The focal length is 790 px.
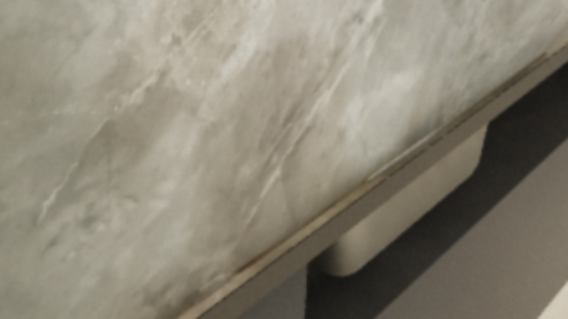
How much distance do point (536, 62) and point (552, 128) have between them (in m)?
0.397

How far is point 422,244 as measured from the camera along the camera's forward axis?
4.191 ft

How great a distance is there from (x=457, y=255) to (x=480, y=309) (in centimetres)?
29.0

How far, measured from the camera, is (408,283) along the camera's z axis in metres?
1.197

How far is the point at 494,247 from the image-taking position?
4.806 feet

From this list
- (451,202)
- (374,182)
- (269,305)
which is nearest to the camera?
(269,305)

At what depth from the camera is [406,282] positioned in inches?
47.27

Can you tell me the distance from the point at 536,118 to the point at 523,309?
0.486 meters

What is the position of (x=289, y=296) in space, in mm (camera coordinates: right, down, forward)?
(7, 158, 910)

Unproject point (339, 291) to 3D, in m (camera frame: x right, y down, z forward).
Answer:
(0.084, 0.198, 1.182)

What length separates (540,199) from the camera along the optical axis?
1581 millimetres

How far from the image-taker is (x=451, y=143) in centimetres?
107.6

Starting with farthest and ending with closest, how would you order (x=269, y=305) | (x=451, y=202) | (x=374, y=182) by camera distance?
(x=451, y=202), (x=374, y=182), (x=269, y=305)

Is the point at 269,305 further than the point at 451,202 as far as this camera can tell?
No

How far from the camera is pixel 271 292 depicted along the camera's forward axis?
0.874m

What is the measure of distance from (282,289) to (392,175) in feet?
0.659

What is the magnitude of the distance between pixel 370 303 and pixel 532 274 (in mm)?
759

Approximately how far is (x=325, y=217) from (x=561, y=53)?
632 millimetres

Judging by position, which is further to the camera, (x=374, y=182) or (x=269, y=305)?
(x=374, y=182)

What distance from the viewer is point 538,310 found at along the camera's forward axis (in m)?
1.964

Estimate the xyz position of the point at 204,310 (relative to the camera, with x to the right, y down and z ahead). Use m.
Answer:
(-0.076, 0.145, 0.763)

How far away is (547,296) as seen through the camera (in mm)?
1983
